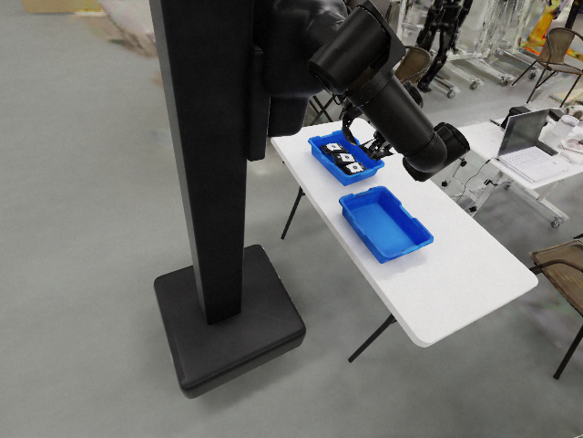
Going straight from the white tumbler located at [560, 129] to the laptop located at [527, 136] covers twenty-two centimetres.
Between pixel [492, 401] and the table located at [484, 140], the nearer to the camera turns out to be pixel [492, 401].
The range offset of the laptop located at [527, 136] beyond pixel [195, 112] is one hundred fifteen centimetres.
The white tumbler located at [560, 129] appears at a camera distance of one hundred eighty-four centimetres.
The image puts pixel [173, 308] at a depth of one hundred forty-three centimetres.
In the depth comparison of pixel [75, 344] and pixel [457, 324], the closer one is pixel [457, 324].
